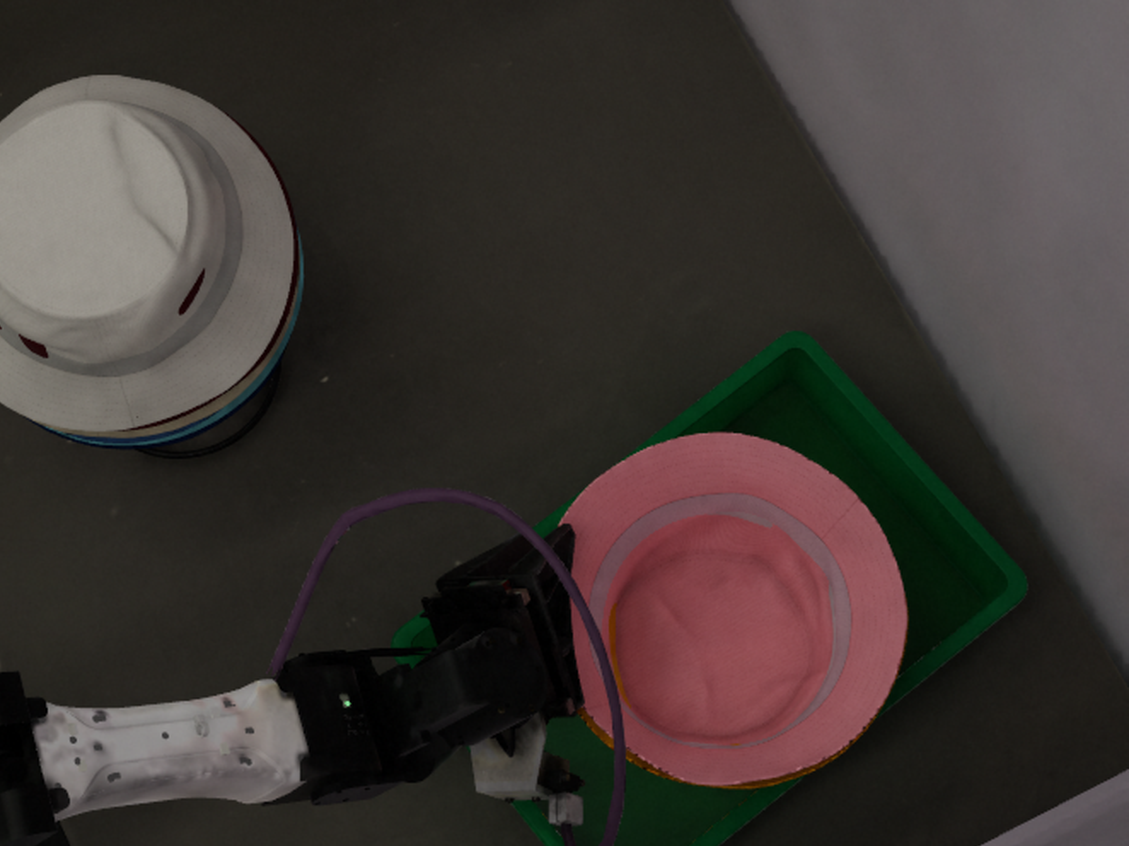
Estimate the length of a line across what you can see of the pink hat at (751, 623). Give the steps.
Actual size ≈ 23.6 cm
Endpoints: (691, 434), (798, 770)
Size in pixels = √((798 − 691)² + (770 − 434)²) = 353 px
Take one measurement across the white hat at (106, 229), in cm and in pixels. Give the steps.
Actual size ≈ 23.4 cm
Endpoints: (58, 83), (169, 417)
Size in pixels = √((169 − 58)² + (417 − 83)²) = 352 px
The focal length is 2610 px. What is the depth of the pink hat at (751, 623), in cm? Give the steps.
Depth = focal length × actual size / size in pixels = 2610 × 23.6 / 353 = 174.5 cm
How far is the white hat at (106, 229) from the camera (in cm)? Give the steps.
Depth = focal length × actual size / size in pixels = 2610 × 23.4 / 352 = 173.5 cm
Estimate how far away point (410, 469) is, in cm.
189.6
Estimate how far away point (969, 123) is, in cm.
166.6
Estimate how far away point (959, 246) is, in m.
1.79
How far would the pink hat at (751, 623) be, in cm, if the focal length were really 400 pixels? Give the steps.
Depth = focal length × actual size / size in pixels = 400 × 23.6 / 353 = 26.7 cm
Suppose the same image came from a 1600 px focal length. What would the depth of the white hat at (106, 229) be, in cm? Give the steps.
Depth = focal length × actual size / size in pixels = 1600 × 23.4 / 352 = 106.4 cm
